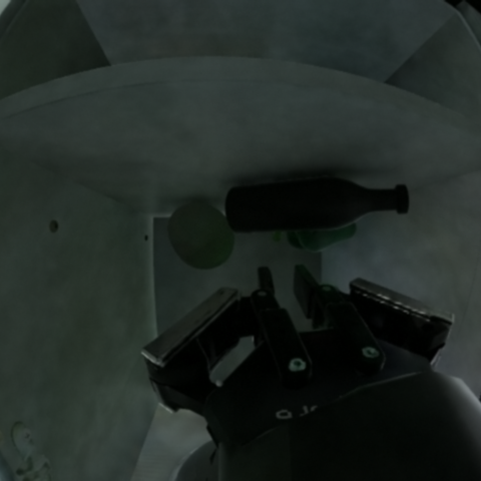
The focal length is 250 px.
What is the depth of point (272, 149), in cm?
10.2
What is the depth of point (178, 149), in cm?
9.8
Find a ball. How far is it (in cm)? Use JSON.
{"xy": [213, 235], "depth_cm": 19.8}
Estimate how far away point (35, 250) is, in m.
0.09
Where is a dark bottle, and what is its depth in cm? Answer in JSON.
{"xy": [299, 210], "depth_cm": 13.1}
